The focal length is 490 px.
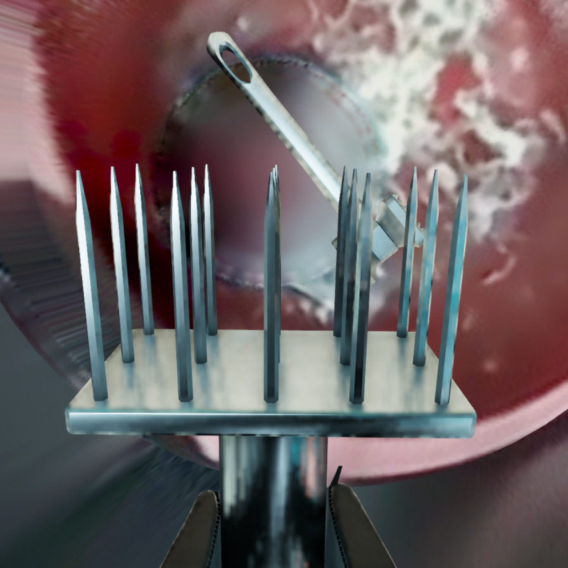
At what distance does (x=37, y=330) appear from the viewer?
0.959 ft

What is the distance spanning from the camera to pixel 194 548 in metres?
0.08

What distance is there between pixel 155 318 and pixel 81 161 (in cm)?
12.9

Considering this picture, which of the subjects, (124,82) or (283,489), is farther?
(124,82)

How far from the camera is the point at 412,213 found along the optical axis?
8.3 centimetres

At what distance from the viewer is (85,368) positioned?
11.82 inches

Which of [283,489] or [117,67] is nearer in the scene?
[283,489]

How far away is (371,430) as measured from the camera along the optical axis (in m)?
0.06

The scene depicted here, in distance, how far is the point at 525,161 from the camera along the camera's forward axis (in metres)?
0.38

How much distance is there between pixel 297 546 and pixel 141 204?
61 millimetres

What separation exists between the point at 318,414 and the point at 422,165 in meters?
0.38

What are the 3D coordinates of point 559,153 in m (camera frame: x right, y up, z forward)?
(0.203, 0.096, 0.364)

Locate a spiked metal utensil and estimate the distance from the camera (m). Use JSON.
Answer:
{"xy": [274, 418], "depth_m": 0.064}

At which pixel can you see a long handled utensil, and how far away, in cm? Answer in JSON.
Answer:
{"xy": [269, 104], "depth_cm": 38.5}

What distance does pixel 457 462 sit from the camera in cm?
29.8

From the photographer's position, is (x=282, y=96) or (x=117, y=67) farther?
(x=282, y=96)

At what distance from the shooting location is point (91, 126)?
14.70 inches

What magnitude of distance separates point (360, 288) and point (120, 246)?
36mm

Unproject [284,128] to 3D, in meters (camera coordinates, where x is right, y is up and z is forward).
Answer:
(0.000, 0.121, 0.386)
